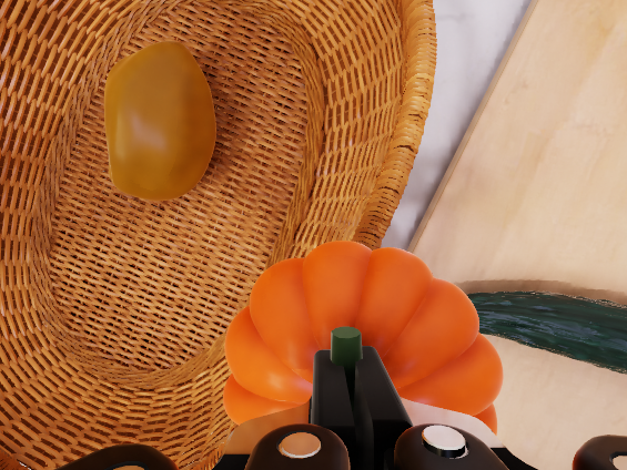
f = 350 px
Tell me the distance from the camera to the dark green cucumber at (596, 323).

Relative to the camera, the dark green cucumber at (596, 323) sits at a depth of 176 mm.

How far off is the brown yellow mango at (154, 156) from whoever took this picture?

The estimated depth of the brown yellow mango at (154, 156) from the camera is 198 mm.

How far apart are the brown yellow mango at (154, 156) and the dark green cucumber at (596, 323) in real space, point to point?

The Euclidean distance from the brown yellow mango at (154, 156) to the dark green cucumber at (596, 323) measures 250 mm.

What's the z-distance of the spot at (496, 298) from the camera?

Along the camera's viewing axis, the spot at (496, 298) is 192 mm out.

depth of the spot at (2, 339)

Seen from the camera, the spot at (2, 339) lies at a depth of 243 mm.

Depth of the spot at (388, 152) from the viewer?

The depth at the spot at (388, 152) is 174 mm.

Which of the two, the spot at (519, 462) or the spot at (62, 462), is further from the camera?

Measured from the camera, the farther of the spot at (519, 462) and the spot at (62, 462) is the spot at (62, 462).

Say the depth of the spot at (537, 210).

Measured from the camera, the spot at (537, 210) is 209 mm away.

